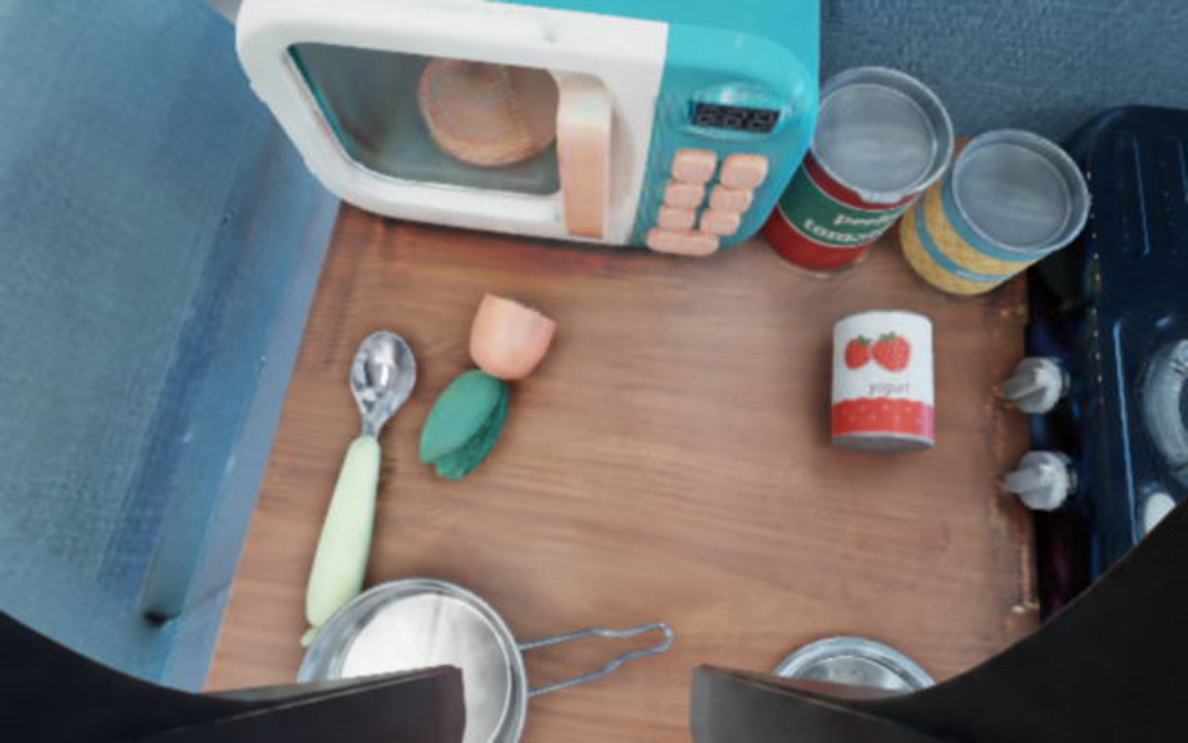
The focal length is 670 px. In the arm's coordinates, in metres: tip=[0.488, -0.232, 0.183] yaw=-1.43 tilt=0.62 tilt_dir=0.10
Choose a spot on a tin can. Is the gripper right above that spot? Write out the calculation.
Tin can: at (988, 240)
Where the gripper would land: (573, 593)
Gap right in the image ~ 0.194 m
Gap up in the image ~ 0.161 m
Image right, in the arm's axes = (cos(yaw), sin(yaw)) = (cos(-1.43), sin(-1.43)) = (0.140, -0.990)
Image up, in the arm's axes = (-sin(yaw), cos(yaw)) = (0.990, 0.140)
Move = gap right * image right + gap up * image up = 0.194 * (0.140, -0.990) + 0.161 * (0.990, 0.140) = (0.187, -0.170) m
New position = tip + move = (0.488, -0.232) + (0.187, -0.170) = (0.675, -0.402) m
Length of the move = sqrt(0.187**2 + (-0.170)**2) = 0.253 m
Lined up (within 0.02 m)? 0.253 >= 0.02, so no
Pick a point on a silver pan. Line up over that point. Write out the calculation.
Silver pan: at (396, 628)
Where the gripper would land: (573, 593)
Gap right in the image ~ -0.083 m
Gap up in the image ~ -0.016 m
Image right, in the arm's axes = (cos(yaw), sin(yaw)) = (cos(-1.43), sin(-1.43)) = (0.140, -0.990)
Image up, in the arm's axes = (-sin(yaw), cos(yaw)) = (0.990, 0.140)
Move = gap right * image right + gap up * image up = -0.083 * (0.140, -0.990) + (-0.016) * (0.990, 0.140) = (-0.027, 0.080) m
New position = tip + move = (0.488, -0.232) + (-0.027, 0.080) = (0.461, -0.152) m
Length of the move = sqrt((-0.027)**2 + 0.080**2) = 0.084 m
Already lined up (within 0.02 m)? 0.084 >= 0.02, so no
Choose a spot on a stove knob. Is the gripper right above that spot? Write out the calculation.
Stove knob: at (1042, 391)
Where the gripper would land: (573, 593)
Gap right in the image ~ 0.229 m
Gap up in the image ~ 0.096 m
Image right, in the arm's axes = (cos(yaw), sin(yaw)) = (cos(-1.43), sin(-1.43)) = (0.140, -0.990)
Image up, in the arm's axes = (-sin(yaw), cos(yaw)) = (0.990, 0.140)
Move = gap right * image right + gap up * image up = 0.229 * (0.140, -0.990) + 0.096 * (0.990, 0.140) = (0.127, -0.213) m
New position = tip + move = (0.488, -0.232) + (0.127, -0.213) = (0.615, -0.445) m
Length of the move = sqrt(0.127**2 + (-0.213)**2) = 0.248 m
Lined up (within 0.02 m)? 0.248 >= 0.02, so no
